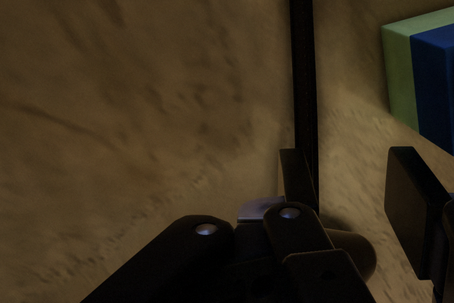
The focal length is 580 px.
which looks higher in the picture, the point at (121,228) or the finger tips the finger tips
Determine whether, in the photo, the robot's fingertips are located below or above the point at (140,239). above
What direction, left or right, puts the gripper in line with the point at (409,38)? right
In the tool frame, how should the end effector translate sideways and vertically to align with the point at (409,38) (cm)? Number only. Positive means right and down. [1.9, -3.9]
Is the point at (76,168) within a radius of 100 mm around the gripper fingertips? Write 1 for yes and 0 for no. 1
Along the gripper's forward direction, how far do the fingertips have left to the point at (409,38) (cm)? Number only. 1.2
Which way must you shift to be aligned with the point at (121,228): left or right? left
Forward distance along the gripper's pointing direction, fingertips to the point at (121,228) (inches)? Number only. 0.4
